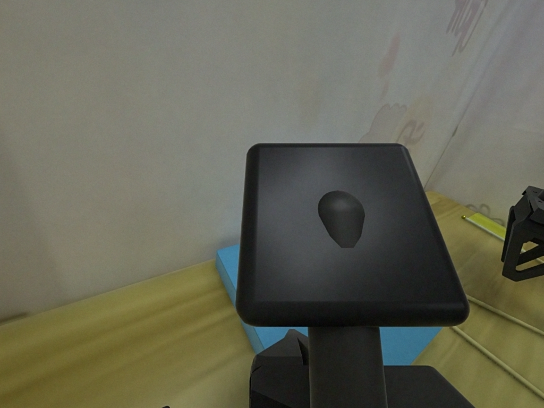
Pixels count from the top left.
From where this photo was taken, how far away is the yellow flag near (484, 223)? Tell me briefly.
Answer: Approximately 54.4 centimetres.
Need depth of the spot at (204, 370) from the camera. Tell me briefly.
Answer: Approximately 18.7 centimetres.
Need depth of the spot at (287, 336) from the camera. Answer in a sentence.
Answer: It's 12.5 centimetres away.
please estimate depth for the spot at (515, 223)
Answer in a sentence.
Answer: The depth is 24.9 centimetres.
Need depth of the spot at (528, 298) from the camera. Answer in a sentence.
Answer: That's 35.3 centimetres.
